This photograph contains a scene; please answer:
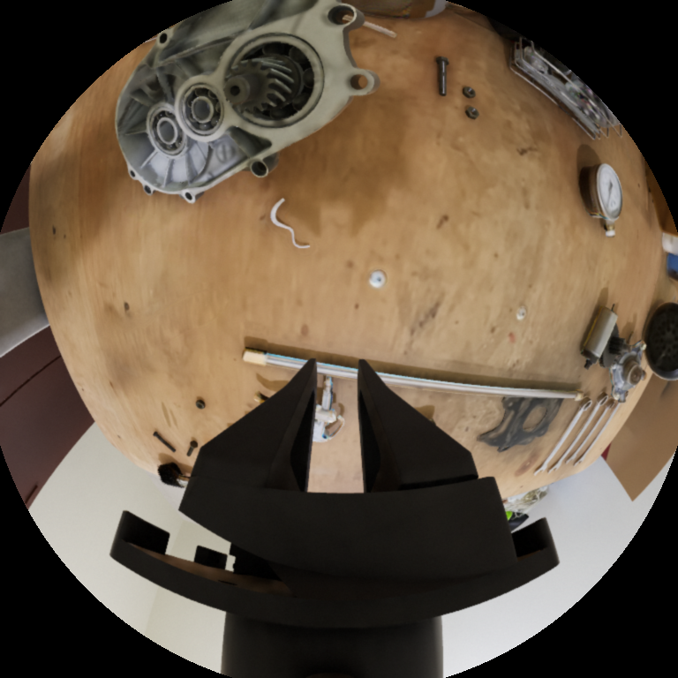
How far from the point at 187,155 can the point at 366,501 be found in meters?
0.205

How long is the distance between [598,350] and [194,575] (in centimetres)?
35.9

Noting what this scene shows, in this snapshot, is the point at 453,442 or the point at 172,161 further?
the point at 172,161

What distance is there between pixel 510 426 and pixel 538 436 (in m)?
0.087

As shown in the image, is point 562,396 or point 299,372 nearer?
point 299,372

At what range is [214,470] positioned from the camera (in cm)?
4.2

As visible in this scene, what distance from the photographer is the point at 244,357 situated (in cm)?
19.1

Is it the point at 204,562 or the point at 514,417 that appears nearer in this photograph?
the point at 204,562

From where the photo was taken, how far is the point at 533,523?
0.031m

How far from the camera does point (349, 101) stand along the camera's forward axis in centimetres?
6.2

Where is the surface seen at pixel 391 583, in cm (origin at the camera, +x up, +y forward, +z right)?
(-4.2, 2.6, 0.9)

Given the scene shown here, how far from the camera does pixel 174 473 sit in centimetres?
27.5

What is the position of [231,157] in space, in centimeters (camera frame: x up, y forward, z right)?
(10.5, 10.5, -6.2)

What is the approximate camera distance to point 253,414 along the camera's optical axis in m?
0.065

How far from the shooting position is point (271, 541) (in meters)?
0.034

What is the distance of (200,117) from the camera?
0.248 feet

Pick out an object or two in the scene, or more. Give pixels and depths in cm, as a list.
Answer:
- silver air blow gun (327, 413): 21.0 cm
- brush (169, 475): 27.0 cm
- metal casting (281, 67): 4.7 cm
- dark grey gasket (516, 435): 25.1 cm
- long metal rod (473, 388): 20.5 cm
